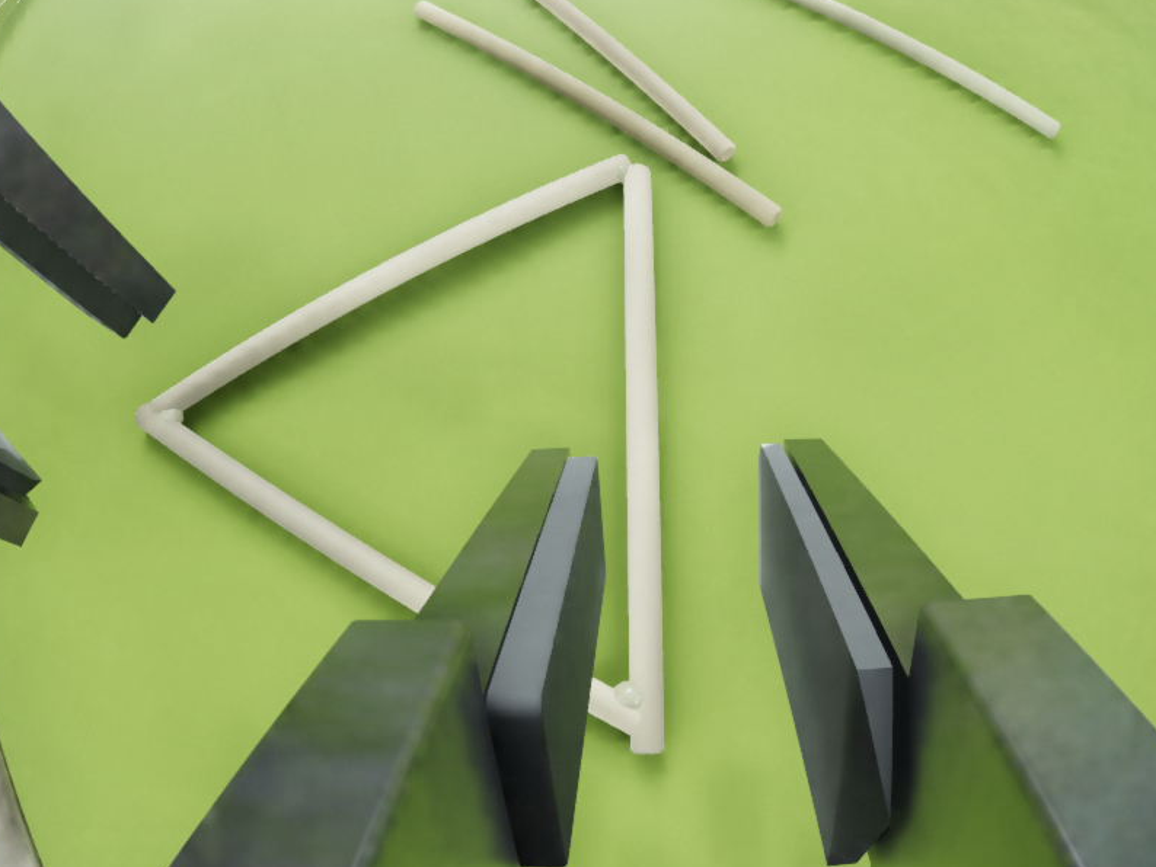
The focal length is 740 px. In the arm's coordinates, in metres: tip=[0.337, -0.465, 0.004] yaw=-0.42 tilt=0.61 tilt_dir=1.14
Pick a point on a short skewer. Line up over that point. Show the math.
Short skewer: pixel (577, 93)
Where the gripper would land: (676, 558)
Gap right in the picture ~ -0.014 m
Gap up in the picture ~ 0.089 m
Picture right, in the arm's axes = (cos(yaw), sin(yaw)) = (cos(-0.42), sin(-0.42)) = (0.913, -0.408)
Picture up, in the arm's axes = (-sin(yaw), cos(yaw)) = (0.408, 0.913)
Move = gap right * picture right + gap up * picture up = -0.014 * (0.913, -0.408) + 0.089 * (0.408, 0.913) = (0.024, 0.087) m
Goal = tip + move = (0.337, -0.465) + (0.024, 0.087) = (0.361, -0.378) m
Distance to move = sqrt(0.024**2 + 0.087**2) = 0.090 m
Lined up before the move (within 0.02 m)? 0.090 >= 0.02, so no
